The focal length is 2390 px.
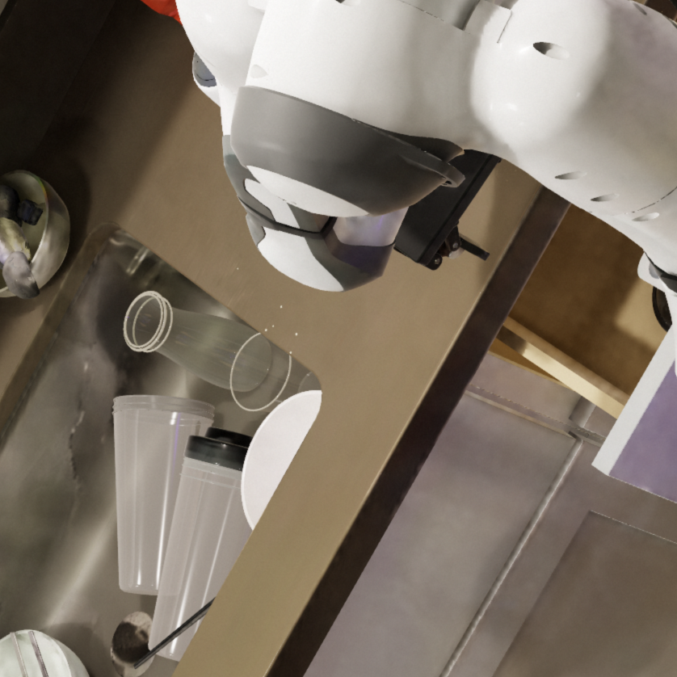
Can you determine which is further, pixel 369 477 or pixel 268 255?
pixel 369 477

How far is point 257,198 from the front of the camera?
1.489m

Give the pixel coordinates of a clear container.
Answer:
(199, 351)

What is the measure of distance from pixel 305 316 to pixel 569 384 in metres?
0.251

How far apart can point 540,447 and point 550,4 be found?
36.43 inches

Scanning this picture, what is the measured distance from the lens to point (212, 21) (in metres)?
1.280

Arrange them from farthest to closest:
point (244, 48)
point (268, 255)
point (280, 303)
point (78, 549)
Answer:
1. point (78, 549)
2. point (280, 303)
3. point (268, 255)
4. point (244, 48)

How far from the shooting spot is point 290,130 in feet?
3.904

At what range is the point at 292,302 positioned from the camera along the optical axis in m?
2.084

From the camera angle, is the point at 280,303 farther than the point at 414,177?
Yes

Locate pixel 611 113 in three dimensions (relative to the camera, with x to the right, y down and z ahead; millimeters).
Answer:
(136, -112, 1185)

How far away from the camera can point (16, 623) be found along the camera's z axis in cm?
245.1

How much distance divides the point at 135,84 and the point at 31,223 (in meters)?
0.169

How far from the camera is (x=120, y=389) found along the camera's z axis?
2400 millimetres

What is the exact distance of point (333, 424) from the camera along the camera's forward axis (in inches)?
79.08

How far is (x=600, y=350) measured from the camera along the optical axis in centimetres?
205.9

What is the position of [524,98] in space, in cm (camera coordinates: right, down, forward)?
(9.2, -11.9, 118.5)

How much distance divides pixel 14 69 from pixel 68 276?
8.44 inches
